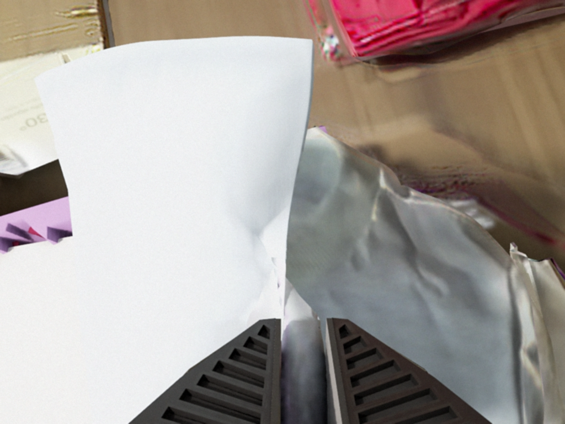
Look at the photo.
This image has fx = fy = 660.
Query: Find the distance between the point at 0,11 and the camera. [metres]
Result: About 0.371 metres.
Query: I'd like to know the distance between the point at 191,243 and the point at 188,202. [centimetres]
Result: About 1.0 centimetres.
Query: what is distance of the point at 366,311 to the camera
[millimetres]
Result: About 251 millimetres.
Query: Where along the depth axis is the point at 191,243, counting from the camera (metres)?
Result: About 0.154 metres.
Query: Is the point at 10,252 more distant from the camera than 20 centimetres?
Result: Yes.
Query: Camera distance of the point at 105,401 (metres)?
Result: About 0.178 metres.
